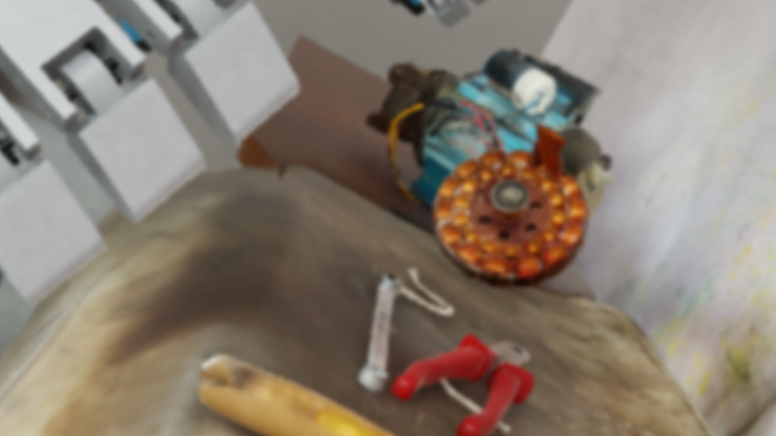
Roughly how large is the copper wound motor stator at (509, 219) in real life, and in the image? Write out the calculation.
Actual size ≈ 12.9 cm
Edge pixels: (433, 219), (588, 219)
Size in pixels = 588 - 433 = 155 px
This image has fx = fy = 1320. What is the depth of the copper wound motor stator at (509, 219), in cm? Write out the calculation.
Depth = focal length * actual size / size in pixels = 1320 * 12.9 / 155 = 109.9 cm
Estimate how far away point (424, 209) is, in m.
1.29
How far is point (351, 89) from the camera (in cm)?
172.1
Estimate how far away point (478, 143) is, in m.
1.26
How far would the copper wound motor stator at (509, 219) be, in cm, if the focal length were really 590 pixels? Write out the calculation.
Depth = focal length * actual size / size in pixels = 590 * 12.9 / 155 = 49.1 cm
